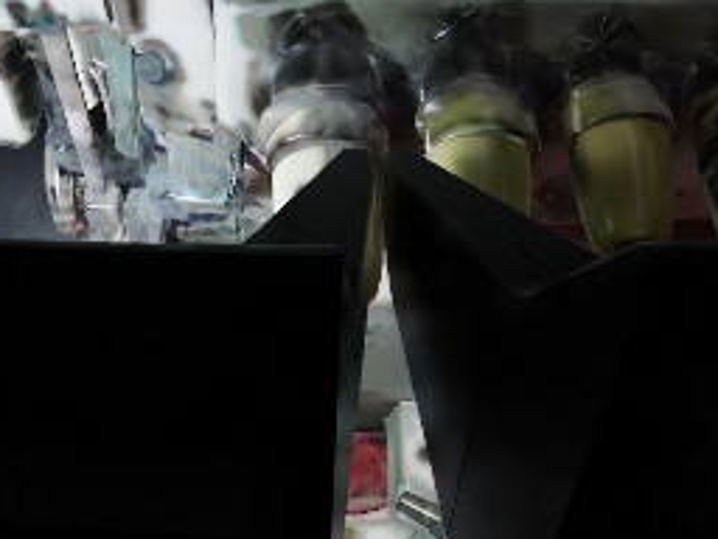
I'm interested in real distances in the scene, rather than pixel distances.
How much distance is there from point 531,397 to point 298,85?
84 millimetres

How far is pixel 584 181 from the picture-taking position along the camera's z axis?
12.7 centimetres

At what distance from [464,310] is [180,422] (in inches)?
1.44

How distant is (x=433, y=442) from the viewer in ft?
0.29

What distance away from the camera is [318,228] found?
0.07 m

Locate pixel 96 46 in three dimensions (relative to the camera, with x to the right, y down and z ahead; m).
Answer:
(-0.059, -0.049, 0.150)

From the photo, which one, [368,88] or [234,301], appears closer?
[234,301]

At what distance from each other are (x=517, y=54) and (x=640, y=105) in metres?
0.03

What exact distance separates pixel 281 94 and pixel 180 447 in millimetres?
92

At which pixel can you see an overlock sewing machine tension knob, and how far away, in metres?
(632, 169), 0.121 metres

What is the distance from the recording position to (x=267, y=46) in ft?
0.42

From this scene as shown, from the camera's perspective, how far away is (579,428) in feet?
0.16

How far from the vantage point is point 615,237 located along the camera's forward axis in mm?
122

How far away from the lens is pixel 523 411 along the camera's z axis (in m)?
0.06

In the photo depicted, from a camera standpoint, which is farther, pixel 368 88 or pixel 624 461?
pixel 368 88

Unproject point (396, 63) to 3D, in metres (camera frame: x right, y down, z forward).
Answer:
(0.007, -0.038, 0.132)

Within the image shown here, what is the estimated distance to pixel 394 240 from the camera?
0.10 metres
